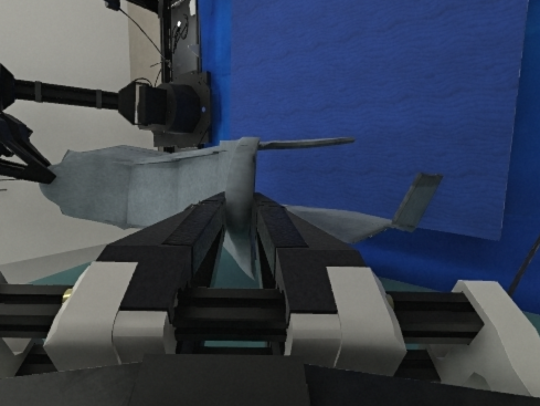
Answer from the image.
[INFO] the point at (x=423, y=341) depth: 3.4 inches
[INFO] the shirt at (x=128, y=180) distance from viewpoint: 13.5 inches
[INFO] depth of the point at (x=491, y=358): 3.2 inches
[INFO] lens-to-point at (x=106, y=210) distance: 13.8 inches
